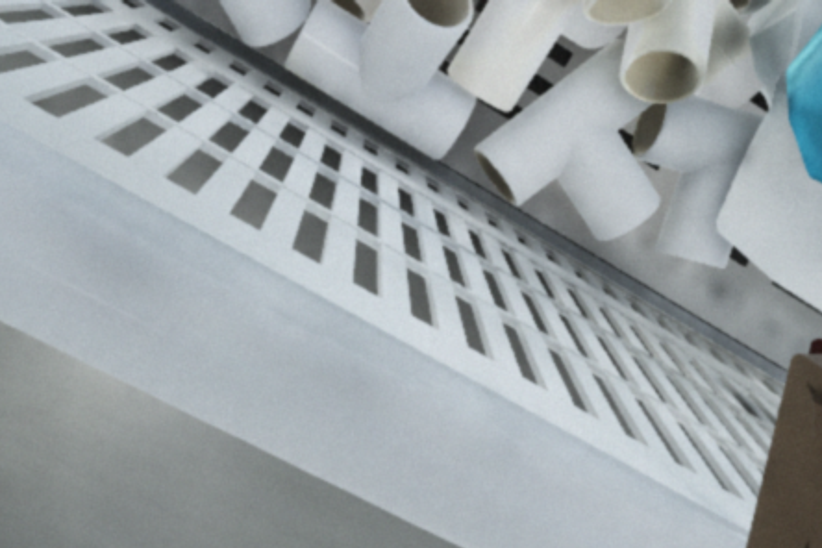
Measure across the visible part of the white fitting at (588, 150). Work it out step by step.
True size: about 4.0 cm
Edge pixels: (544, 92), (643, 221)
Size in the image = sqrt((643 - 544)^2 + (221 - 92)^2) = 163 px
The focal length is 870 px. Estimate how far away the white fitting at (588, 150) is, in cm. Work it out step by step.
Depth = focal length * true size / size in the image = 870 * 4.0 / 163 = 21.3 cm
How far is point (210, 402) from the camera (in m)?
0.093
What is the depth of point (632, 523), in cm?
10.3
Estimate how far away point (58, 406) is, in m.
0.231
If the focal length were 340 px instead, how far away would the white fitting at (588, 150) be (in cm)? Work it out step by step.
Depth = focal length * true size / size in the image = 340 * 4.0 / 163 = 8.3 cm
